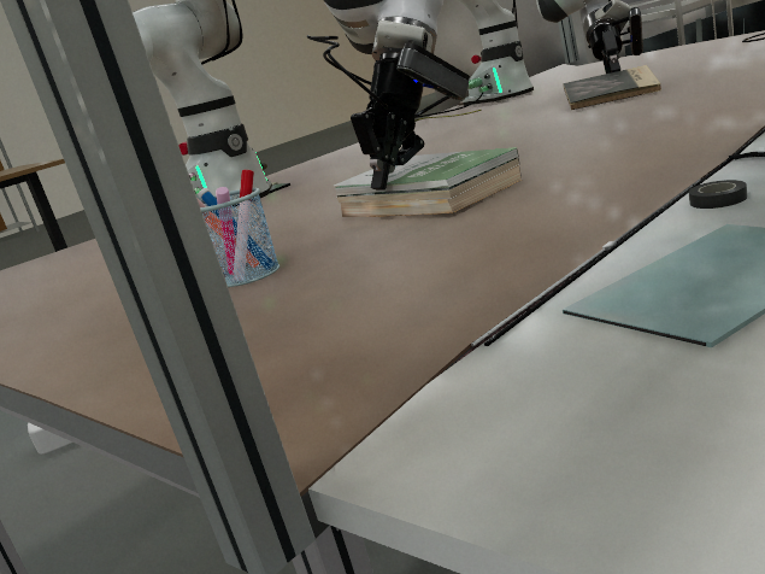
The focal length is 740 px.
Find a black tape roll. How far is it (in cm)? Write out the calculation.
Pixel: (702, 195)
Edge pixels: (689, 197), (746, 191)
Size in the image = sqrt((746 - 689)**2 + (197 - 191)**2) = 57 px
True size ~ 5.8 cm
Depth = focal length * true size / size in the image = 740 * 5.8 / 57 = 75.3 cm
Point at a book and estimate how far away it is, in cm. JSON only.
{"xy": [468, 183], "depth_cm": 103.1}
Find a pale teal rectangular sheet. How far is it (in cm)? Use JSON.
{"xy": [760, 267], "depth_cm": 60.5}
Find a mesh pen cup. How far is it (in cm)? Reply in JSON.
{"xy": [249, 277], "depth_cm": 92.2}
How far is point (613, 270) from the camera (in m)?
0.685
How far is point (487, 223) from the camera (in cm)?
93.5
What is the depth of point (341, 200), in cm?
115.3
